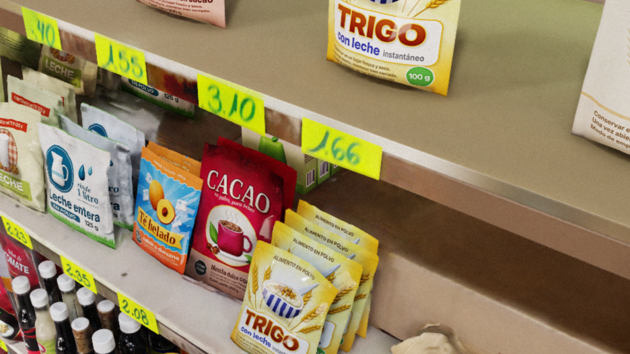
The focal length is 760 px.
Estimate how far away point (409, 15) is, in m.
0.523
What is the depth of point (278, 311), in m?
0.774
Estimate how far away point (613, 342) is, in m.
0.649
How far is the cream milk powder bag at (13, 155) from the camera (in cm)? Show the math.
Real size: about 14.3 cm
Edge pixels: (11, 102), (16, 200)
Size in the image = sqrt((16 - 11)^2 + (200 - 102)^2) = 98 px
Depth = focal length * real size / size in the image = 760 * 14.3 / 98 = 110.9 cm
